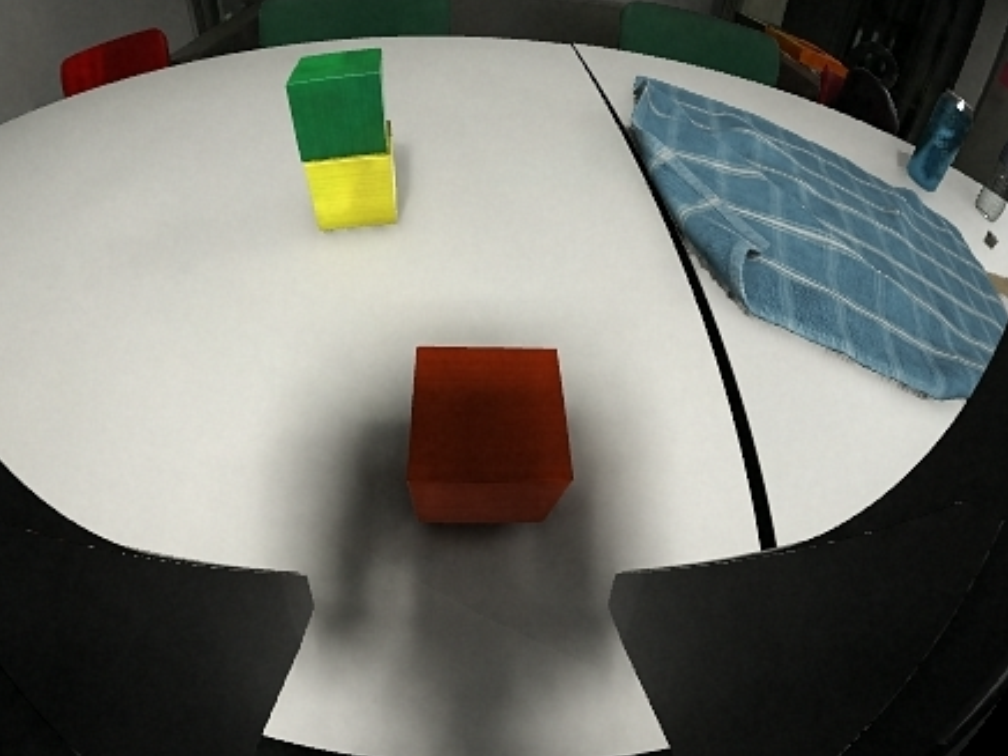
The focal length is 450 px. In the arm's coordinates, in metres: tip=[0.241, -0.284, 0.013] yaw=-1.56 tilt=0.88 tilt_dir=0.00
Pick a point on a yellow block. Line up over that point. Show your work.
Yellow block: pixel (373, 179)
Going straight down, the gripper lands at: (457, 611)
Error right in the image ≈ -0.049 m
Error up in the image ≈ 0.216 m
Image right, in the arm's axes = (cos(yaw), sin(yaw)) = (cos(-1.56), sin(-1.56)) = (0.011, -1.000)
Image up, in the arm's axes = (-sin(yaw), cos(yaw)) = (1.000, 0.011)
Move = error right · image right + error up · image up = -0.049 · (0.011, -1.000) + 0.216 · (1.000, 0.011) = (0.215, 0.051) m
New position = tip + move = (0.241, -0.284) + (0.215, 0.051) = (0.456, -0.233) m
Length of the move = √(0.215² + 0.051²) = 0.221 m
Already lined up (within 0.02 m)? 0.221 ≥ 0.02, so no
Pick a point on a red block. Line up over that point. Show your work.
Red block: pixel (514, 449)
Going straight down, the gripper lands at: (457, 611)
Error right in the image ≈ 0.016 m
Error up in the image ≈ 0.045 m
Image right, in the arm's axes = (cos(yaw), sin(yaw)) = (cos(-1.56), sin(-1.56)) = (0.011, -1.000)
Image up, in the arm's axes = (-sin(yaw), cos(yaw)) = (1.000, 0.011)
Move = error right · image right + error up · image up = 0.016 · (0.011, -1.000) + 0.045 · (1.000, 0.011) = (0.045, -0.016) m
New position = tip + move = (0.241, -0.284) + (0.045, -0.016) = (0.286, -0.300) m
Length of the move = √(0.045² + (-0.016)²) = 0.048 m
Already lined up (within 0.02 m)? 0.048 ≥ 0.02, so no
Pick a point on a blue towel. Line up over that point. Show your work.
Blue towel: pixel (861, 292)
Going straight down, the gripper lands at: (457, 611)
Error right in the image ≈ 0.310 m
Error up in the image ≈ 0.166 m
Image right, in the arm's axes = (cos(yaw), sin(yaw)) = (cos(-1.56), sin(-1.56)) = (0.011, -1.000)
Image up, in the arm's axes = (-sin(yaw), cos(yaw)) = (1.000, 0.011)
Move = error right · image right + error up · image up = 0.310 · (0.011, -1.000) + 0.166 · (1.000, 0.011) = (0.169, -0.308) m
New position = tip + move = (0.241, -0.284) + (0.169, -0.308) = (0.410, -0.592) m
Length of the move = √(0.169² + (-0.308)²) = 0.351 m
Already lined up (within 0.02 m)? 0.351 ≥ 0.02, so no
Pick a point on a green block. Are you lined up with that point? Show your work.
Green block: pixel (322, 114)
Going straight down, the gripper lands at: (457, 611)
Error right in the image ≈ -0.072 m
Error up in the image ≈ 0.216 m
Image right, in the arm's axes = (cos(yaw), sin(yaw)) = (cos(-1.56), sin(-1.56)) = (0.011, -1.000)
Image up, in the arm's axes = (-sin(yaw), cos(yaw)) = (1.000, 0.011)
Move = error right · image right + error up · image up = -0.072 · (0.011, -1.000) + 0.216 · (1.000, 0.011) = (0.215, 0.074) m
New position = tip + move = (0.241, -0.284) + (0.215, 0.074) = (0.456, -0.210) m
Length of the move = √(0.215² + 0.074²) = 0.227 m
Lined up (within 0.02 m)? 0.227 ≥ 0.02, so no
